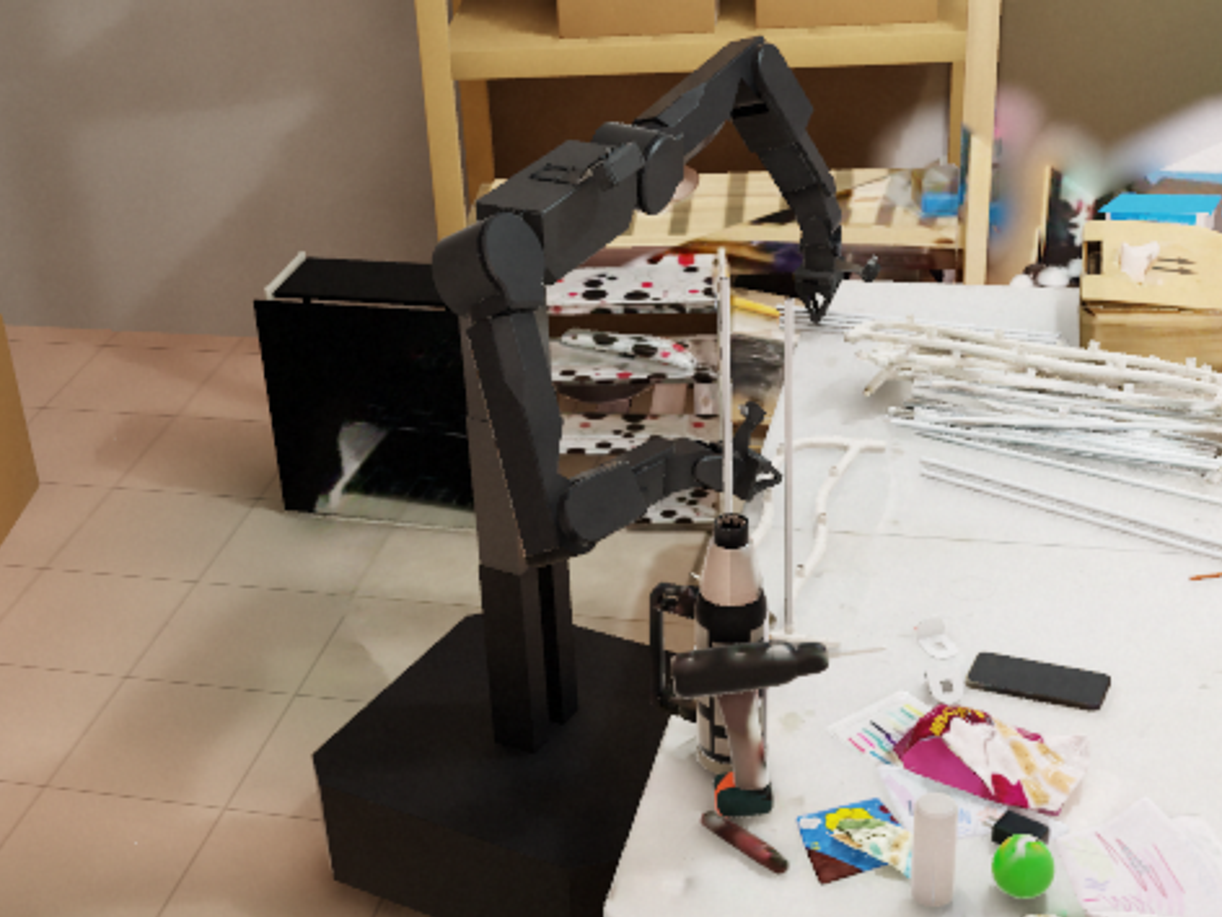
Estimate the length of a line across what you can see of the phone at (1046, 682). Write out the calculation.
Physical size ≈ 17.4 cm
Opposite edges: (970, 668), (1107, 694)
Apparent size = √((1107 - 970)² + (694 - 668)²) = 139 px
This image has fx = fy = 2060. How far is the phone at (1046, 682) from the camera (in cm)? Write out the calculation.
Distance from the camera = focal length · physical size / apparent size = 2060 · 17.4 / 139 = 257.9 cm
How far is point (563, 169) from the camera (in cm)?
294.1
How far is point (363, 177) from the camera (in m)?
5.20
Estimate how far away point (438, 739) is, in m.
3.51
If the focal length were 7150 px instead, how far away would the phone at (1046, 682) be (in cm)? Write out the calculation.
Distance from the camera = focal length · physical size / apparent size = 7150 · 17.4 / 139 = 895.0 cm
